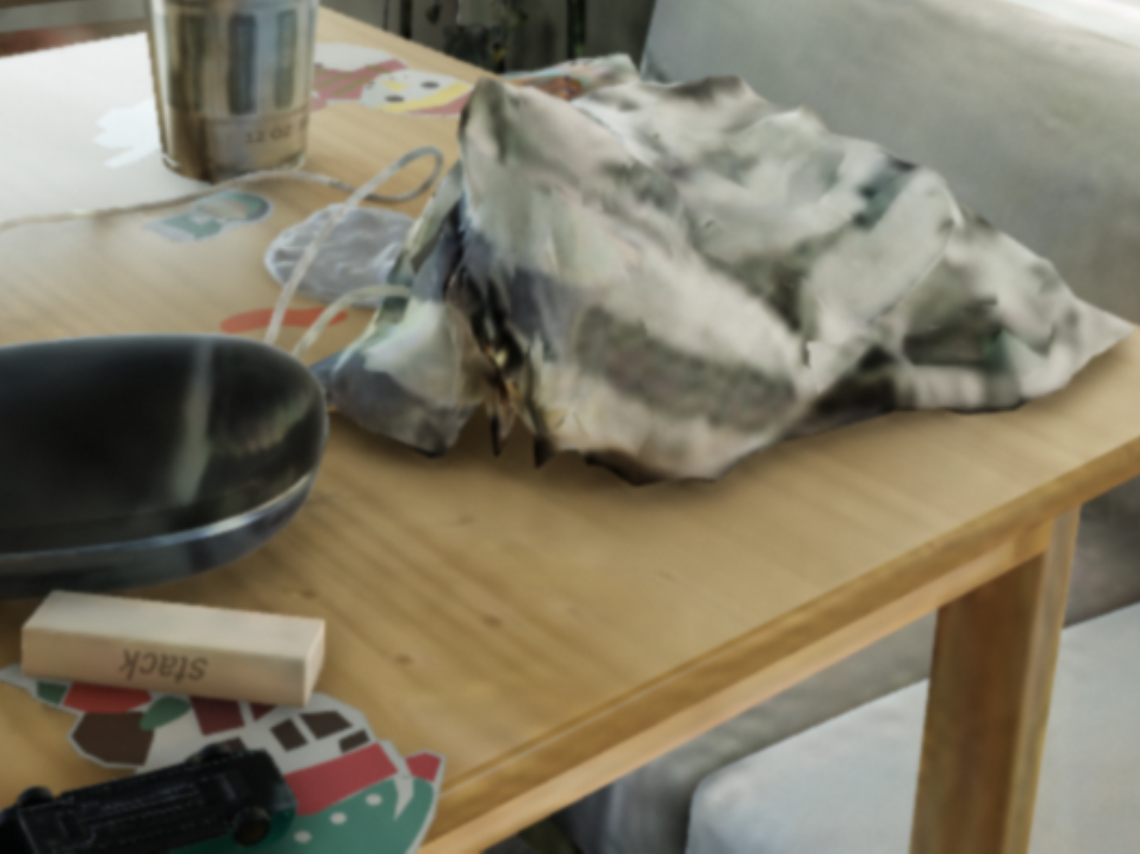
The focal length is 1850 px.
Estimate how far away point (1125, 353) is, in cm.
69.1
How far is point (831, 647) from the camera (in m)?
0.63
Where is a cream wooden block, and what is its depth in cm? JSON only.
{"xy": [148, 662], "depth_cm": 47.5}
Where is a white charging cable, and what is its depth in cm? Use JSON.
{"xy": [290, 284], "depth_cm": 66.9}
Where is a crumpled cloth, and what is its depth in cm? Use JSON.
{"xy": [697, 279], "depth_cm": 58.3}
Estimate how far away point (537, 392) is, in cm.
56.9
